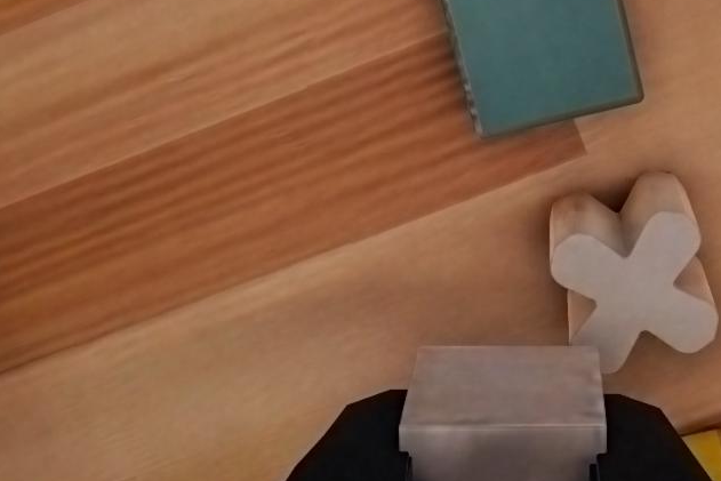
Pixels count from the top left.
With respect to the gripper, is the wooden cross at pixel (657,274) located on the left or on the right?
right
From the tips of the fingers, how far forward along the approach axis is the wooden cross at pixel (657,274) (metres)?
0.024 meters
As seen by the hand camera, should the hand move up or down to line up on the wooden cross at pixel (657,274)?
up
